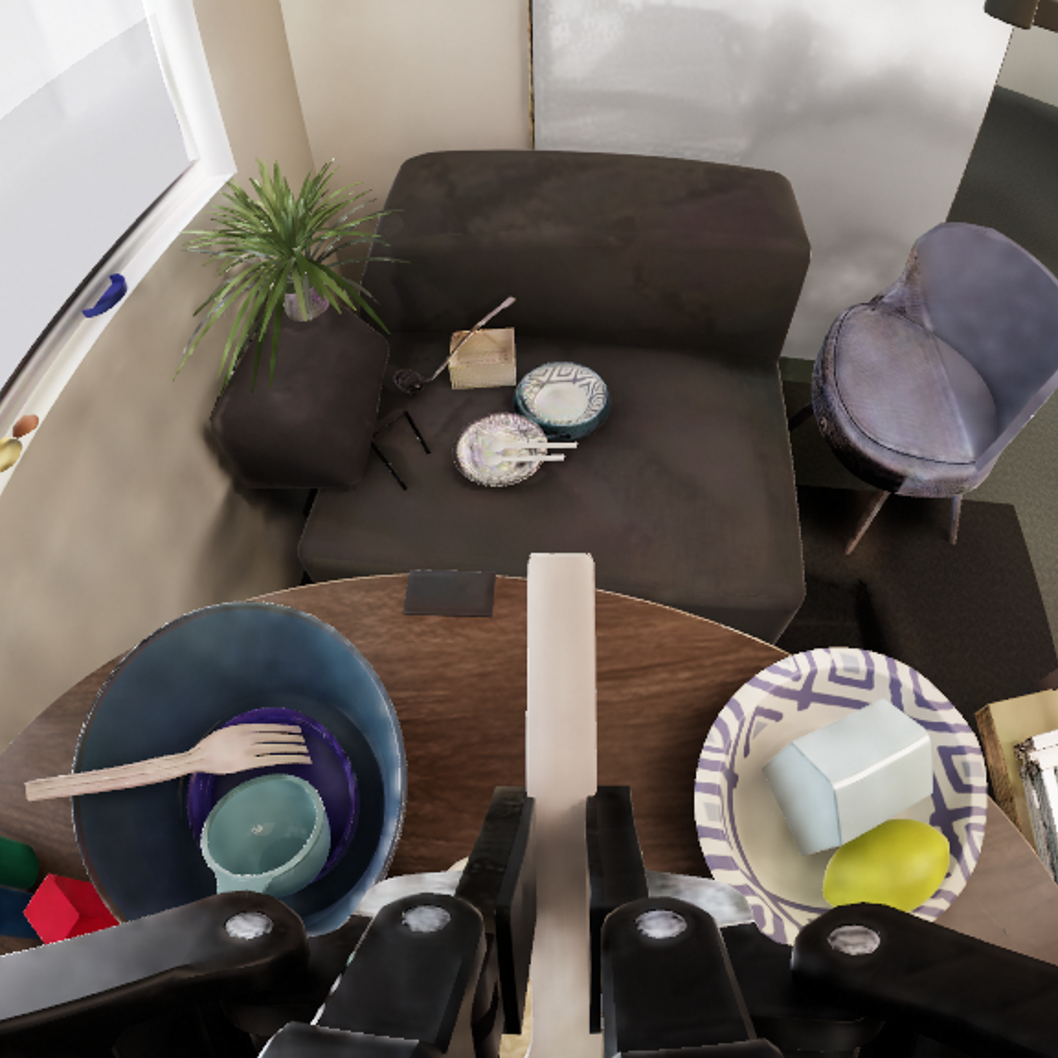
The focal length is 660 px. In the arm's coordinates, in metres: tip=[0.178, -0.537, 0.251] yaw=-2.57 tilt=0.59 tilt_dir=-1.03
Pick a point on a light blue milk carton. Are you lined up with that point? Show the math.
Light blue milk carton: pixel (812, 783)
Where the gripper would land: (574, 885)
Offset right in the picture: about 0.099 m
Offset up in the picture: about 0.035 m
Picture right, in the arm's axes = (cos(yaw), sin(yaw)) = (cos(-2.57), sin(-2.57)) = (-0.841, -0.541)
Picture up, in the arm's axes = (-sin(yaw), cos(yaw)) = (0.541, -0.841)
Move = offset right * picture right + offset up * picture up = 0.099 * (-0.841, -0.541) + 0.035 * (0.541, -0.841) = (-0.064, -0.083) m
New position = tip + move = (0.178, -0.537) + (-0.064, -0.083) = (0.114, -0.620) m
Length of the move = sqrt((-0.064)^2 + (-0.083)^2) = 0.105 m
Lined up (within 0.02 m)? 0.105 >= 0.02, so no
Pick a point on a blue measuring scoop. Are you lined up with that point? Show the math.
Blue measuring scoop: pixel (274, 818)
Where the gripper would land: (574, 885)
Offset right in the picture: about -0.149 m
Offset up in the picture: about 0.020 m
Picture right, in the arm's axes = (cos(yaw), sin(yaw)) = (cos(-2.57), sin(-2.57)) = (-0.841, -0.541)
Picture up, in the arm's axes = (-sin(yaw), cos(yaw)) = (0.541, -0.841)
Move = offset right * picture right + offset up * picture up = -0.149 * (-0.841, -0.541) + 0.020 * (0.541, -0.841) = (0.136, 0.064) m
New position = tip + move = (0.178, -0.537) + (0.136, 0.064) = (0.314, -0.473) m
Length of the move = sqrt(0.136^2 + 0.064^2) = 0.150 m
Lined up (within 0.02 m)? 0.150 >= 0.02, so no
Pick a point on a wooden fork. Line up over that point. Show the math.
Wooden fork: pixel (234, 750)
Where the gripper would land: (574, 885)
Offset right in the picture: about -0.162 m
Offset up in the picture: about 0.047 m
Picture right, in the arm's axes = (cos(yaw), sin(yaw)) = (cos(-2.57), sin(-2.57)) = (-0.841, -0.541)
Picture up, in the arm's axes = (-sin(yaw), cos(yaw)) = (0.541, -0.841)
Move = offset right * picture right + offset up * picture up = -0.162 * (-0.841, -0.541) + 0.047 * (0.541, -0.841) = (0.162, 0.048) m
New position = tip + move = (0.178, -0.537) + (0.162, 0.048) = (0.340, -0.489) m
Length of the move = sqrt(0.162^2 + 0.048^2) = 0.169 m
Lined up before the move (within 0.02 m)? 0.169 >= 0.02, so no
